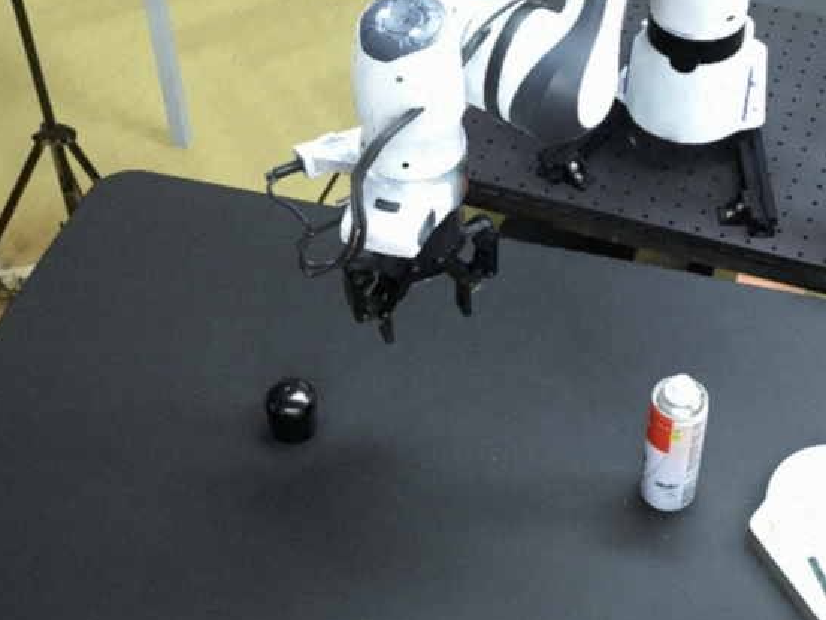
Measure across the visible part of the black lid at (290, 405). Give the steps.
Real size ≈ 6.6 cm
Endpoints: (287, 378), (296, 443)
Apparent size = √((296 − 287)² + (443 − 378)²) = 66 px
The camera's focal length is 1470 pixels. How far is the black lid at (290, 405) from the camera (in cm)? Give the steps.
Distance from the camera = focal length × real size ÷ apparent size = 1470 × 6.6 ÷ 66 = 147.0 cm
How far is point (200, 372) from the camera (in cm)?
150.9
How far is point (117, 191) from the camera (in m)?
1.696
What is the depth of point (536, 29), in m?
1.156
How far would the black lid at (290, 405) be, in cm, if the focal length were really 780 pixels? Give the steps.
Distance from the camera = focal length × real size ÷ apparent size = 780 × 6.6 ÷ 66 = 78.0 cm
